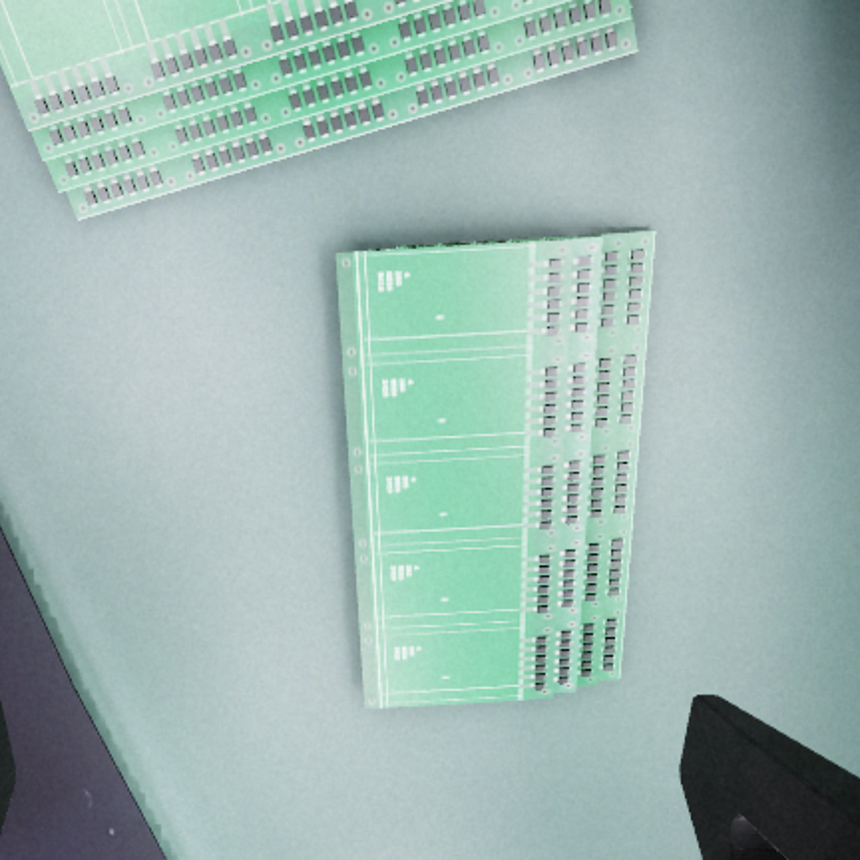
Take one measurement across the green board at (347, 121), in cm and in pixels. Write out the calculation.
Actual span ≈ 19.3 cm
Edges: (73, 209), (634, 31)
Span in pixels = √((634 − 73)² + (209 − 31)²) = 589 px
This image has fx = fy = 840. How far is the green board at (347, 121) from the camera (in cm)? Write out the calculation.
Distance from the camera = focal length × actual span / span in pixels = 840 × 19.3 / 589 = 27.5 cm
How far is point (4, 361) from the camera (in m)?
0.309
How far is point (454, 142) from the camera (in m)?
0.283
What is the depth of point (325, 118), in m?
0.276
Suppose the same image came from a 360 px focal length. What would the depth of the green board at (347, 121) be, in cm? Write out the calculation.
Distance from the camera = focal length × actual span / span in pixels = 360 × 19.3 / 589 = 11.8 cm
